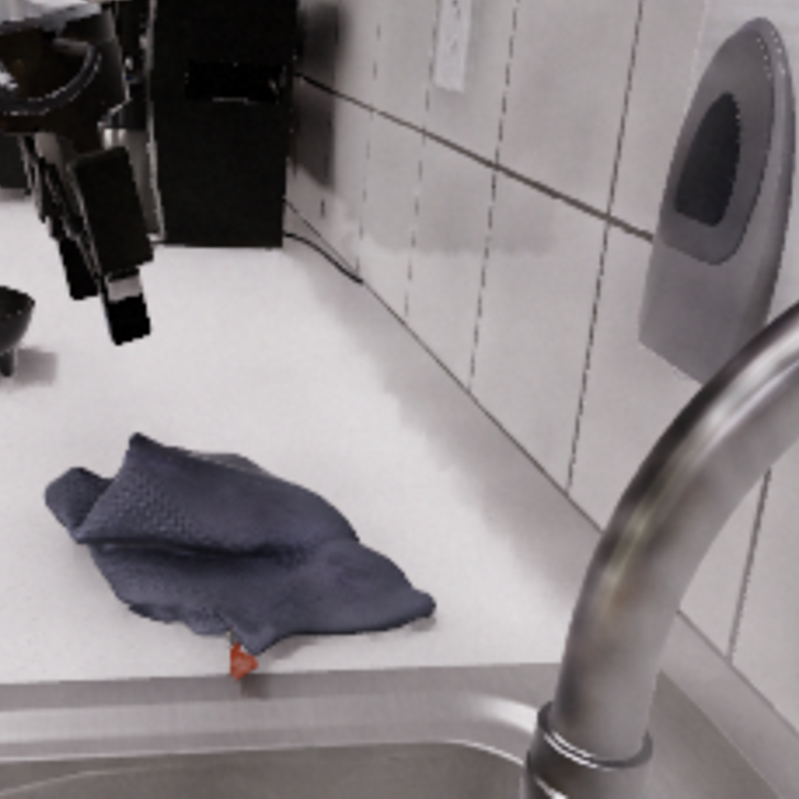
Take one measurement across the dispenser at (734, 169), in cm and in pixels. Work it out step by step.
Actual size ≈ 14.0 cm
Endpoints: (690, 376), (767, 18)
Apparent size = sqrt((767 - 690)^2 + (376 - 18)^2) = 366 px
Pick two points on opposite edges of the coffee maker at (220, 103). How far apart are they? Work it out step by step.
Actual size ≈ 18.4 cm
Endpoints: (146, 101), (293, 106)
Apparent size = sqrt((293 - 146)^2 + (106 - 101)^2) = 147 px
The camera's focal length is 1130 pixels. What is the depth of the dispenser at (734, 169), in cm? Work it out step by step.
Distance = focal length * actual size / apparent size = 1130 * 14.0 / 366 = 43.2 cm
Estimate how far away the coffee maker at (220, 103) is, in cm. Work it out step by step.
Distance = focal length * actual size / apparent size = 1130 * 18.4 / 147 = 141.4 cm
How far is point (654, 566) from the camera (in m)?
0.19
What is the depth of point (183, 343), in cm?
108.8
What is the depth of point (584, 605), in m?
0.20
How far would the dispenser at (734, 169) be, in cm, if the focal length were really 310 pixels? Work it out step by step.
Distance = focal length * actual size / apparent size = 310 * 14.0 / 366 = 11.9 cm
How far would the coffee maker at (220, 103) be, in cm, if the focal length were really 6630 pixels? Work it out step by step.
Distance = focal length * actual size / apparent size = 6630 * 18.4 / 147 = 829.9 cm
